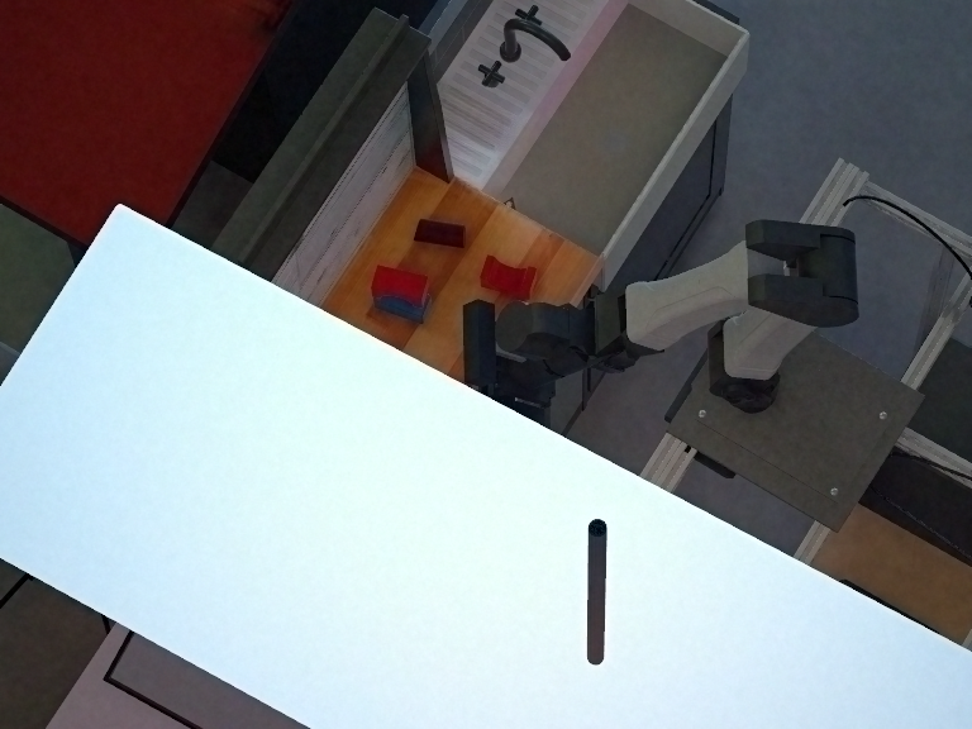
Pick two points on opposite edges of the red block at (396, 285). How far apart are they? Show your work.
True span ≈ 6.2 cm
Opposite edges: (373, 280), (426, 292)
Span in pixels = √((426 - 373)² + (292 - 280)²) = 54 px
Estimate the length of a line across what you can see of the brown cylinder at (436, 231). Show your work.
True span ≈ 5.8 cm
Opposite edges: (416, 229), (465, 236)
Span in pixels = √((465 - 416)² + (236 - 229)²) = 49 px
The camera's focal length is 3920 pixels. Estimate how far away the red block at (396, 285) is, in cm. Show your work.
Distance from the camera = focal length × true span / span in pixels = 3920 × 6.2 / 54 = 450.1 cm
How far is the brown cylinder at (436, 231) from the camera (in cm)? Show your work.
Distance from the camera = focal length × true span / span in pixels = 3920 × 5.8 / 49 = 464.0 cm
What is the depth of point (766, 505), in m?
5.010
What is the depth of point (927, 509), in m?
4.698
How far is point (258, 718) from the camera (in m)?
4.189
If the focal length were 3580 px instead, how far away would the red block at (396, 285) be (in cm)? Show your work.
Distance from the camera = focal length × true span / span in pixels = 3580 × 6.2 / 54 = 411.0 cm
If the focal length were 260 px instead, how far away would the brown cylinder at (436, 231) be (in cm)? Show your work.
Distance from the camera = focal length × true span / span in pixels = 260 × 5.8 / 49 = 30.8 cm
